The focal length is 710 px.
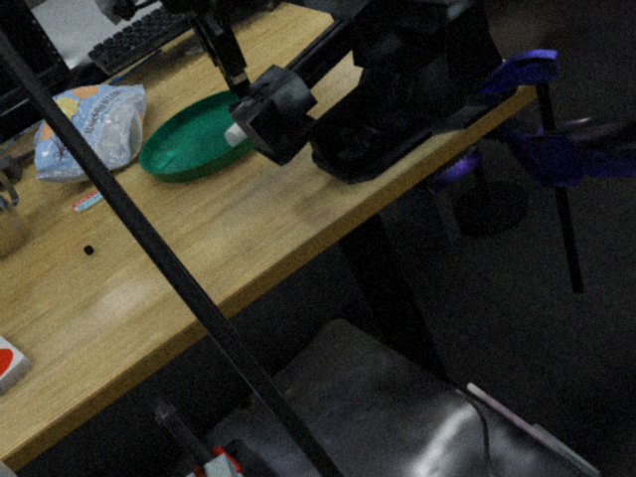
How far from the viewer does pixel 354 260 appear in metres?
1.210

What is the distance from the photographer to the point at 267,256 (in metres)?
0.677

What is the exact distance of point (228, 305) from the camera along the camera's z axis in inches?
25.90

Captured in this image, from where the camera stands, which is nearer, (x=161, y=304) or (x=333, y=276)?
(x=161, y=304)

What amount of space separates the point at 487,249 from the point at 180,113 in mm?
949

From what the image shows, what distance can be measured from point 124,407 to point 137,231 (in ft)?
5.557

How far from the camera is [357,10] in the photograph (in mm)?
668

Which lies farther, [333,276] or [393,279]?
[333,276]

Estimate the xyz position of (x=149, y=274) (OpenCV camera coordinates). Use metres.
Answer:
(-0.173, 0.037, 0.733)

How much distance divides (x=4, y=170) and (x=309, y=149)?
20.21 inches

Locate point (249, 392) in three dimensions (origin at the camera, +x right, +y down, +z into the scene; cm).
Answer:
(-15.6, 35.2, 163.8)

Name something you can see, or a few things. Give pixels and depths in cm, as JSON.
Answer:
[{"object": "keyboard", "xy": [144, 29], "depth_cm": 117.1}]

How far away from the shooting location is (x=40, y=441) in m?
0.617

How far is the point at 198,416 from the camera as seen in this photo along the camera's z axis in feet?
5.384

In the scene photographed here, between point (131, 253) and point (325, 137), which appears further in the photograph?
point (131, 253)

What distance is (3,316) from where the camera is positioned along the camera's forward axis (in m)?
0.783

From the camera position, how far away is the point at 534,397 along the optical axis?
1342 mm

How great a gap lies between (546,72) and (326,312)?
3.721 feet
